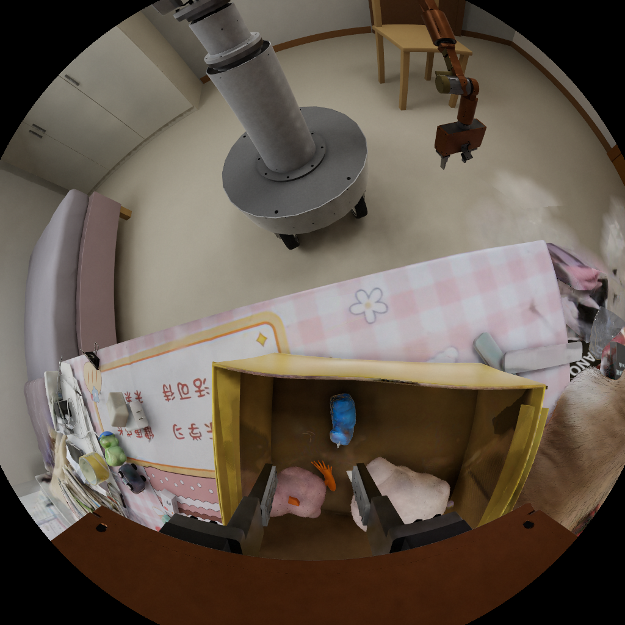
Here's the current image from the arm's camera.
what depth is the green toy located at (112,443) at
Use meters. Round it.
~0.31 m
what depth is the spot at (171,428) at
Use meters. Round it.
~0.29 m
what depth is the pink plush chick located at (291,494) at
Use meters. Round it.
~0.19 m
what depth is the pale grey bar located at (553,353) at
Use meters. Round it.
~0.18 m
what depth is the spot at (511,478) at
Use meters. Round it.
~0.10 m
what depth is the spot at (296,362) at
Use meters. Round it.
~0.21 m
